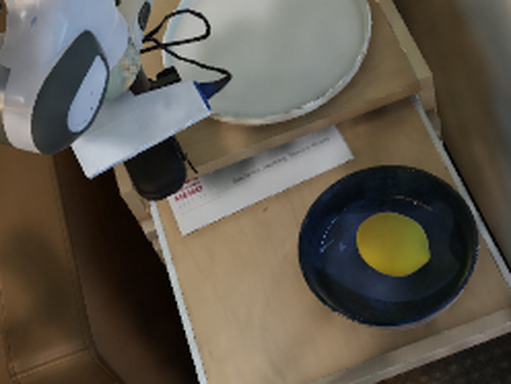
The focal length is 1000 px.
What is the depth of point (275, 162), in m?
1.205
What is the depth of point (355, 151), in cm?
119.1
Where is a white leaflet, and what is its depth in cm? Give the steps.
Location: (312, 157)
Endpoints: (173, 213), (343, 137)
Size in pixels = sqrt((343 - 173)**2 + (213 - 137)**2) = 186 px
Actual size ~ 22.3 cm
Depth = focal length * actual size / size in pixels = 1000 * 22.3 / 186 = 119.9 cm
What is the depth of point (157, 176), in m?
1.095
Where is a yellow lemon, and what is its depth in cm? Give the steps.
Location: (394, 248)
Endpoints: (356, 244), (428, 244)
Size in pixels = 428 - 356 = 72 px
Actual size ~ 7.4 cm
Depth = focal length * actual size / size in pixels = 1000 * 7.4 / 72 = 102.8 cm
